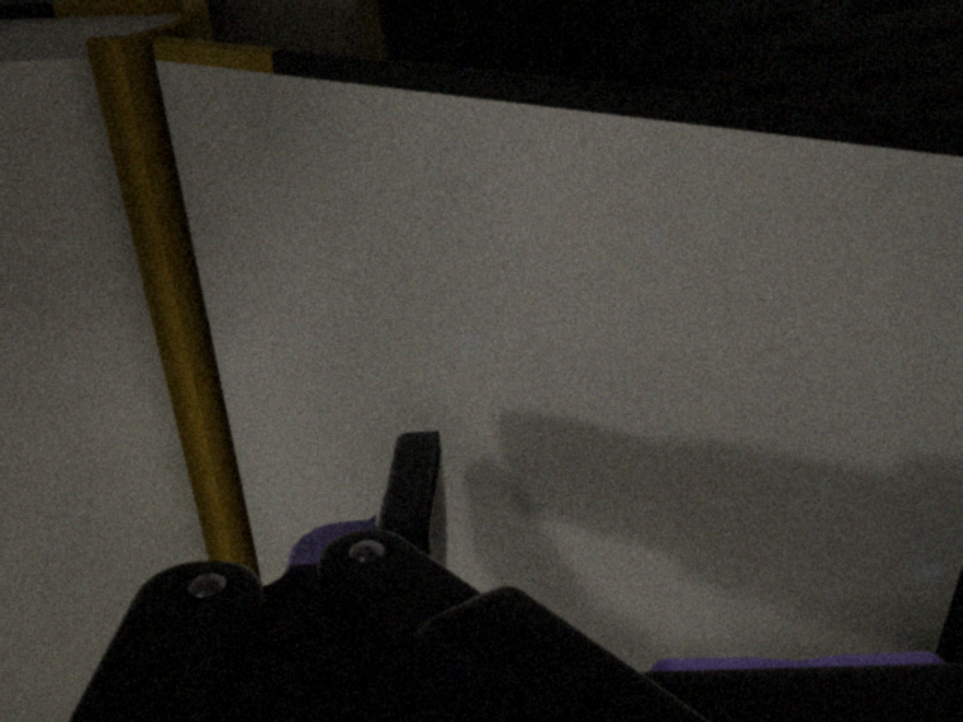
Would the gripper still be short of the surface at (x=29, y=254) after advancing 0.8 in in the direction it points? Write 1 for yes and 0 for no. 1
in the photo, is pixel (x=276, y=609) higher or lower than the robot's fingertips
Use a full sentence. Pixel (x=276, y=609) is lower in the photo.
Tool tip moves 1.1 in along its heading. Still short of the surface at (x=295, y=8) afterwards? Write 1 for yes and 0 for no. 1
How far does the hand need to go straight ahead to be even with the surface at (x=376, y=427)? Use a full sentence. The remaining forward travel before the fingers are even with the surface at (x=376, y=427) is 0.6 in.
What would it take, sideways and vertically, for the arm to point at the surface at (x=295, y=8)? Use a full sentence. The end effector points straight at the surface at (x=295, y=8) after shifting 3.0 in left and 3.0 in up.
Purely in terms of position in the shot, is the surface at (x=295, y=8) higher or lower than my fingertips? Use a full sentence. In the shot, the surface at (x=295, y=8) appears higher than the fingertips.
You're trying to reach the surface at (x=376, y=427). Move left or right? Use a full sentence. Relative to the end effector, the surface at (x=376, y=427) falls on the left.
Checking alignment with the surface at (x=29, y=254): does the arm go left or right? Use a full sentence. The surface at (x=29, y=254) is positioned to the gripper's left.
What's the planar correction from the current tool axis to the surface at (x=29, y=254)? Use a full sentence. In gripper coordinates, pointing the fingers straight at the surface at (x=29, y=254) calls for a shift of 5.0 in left and 1.1 in up.
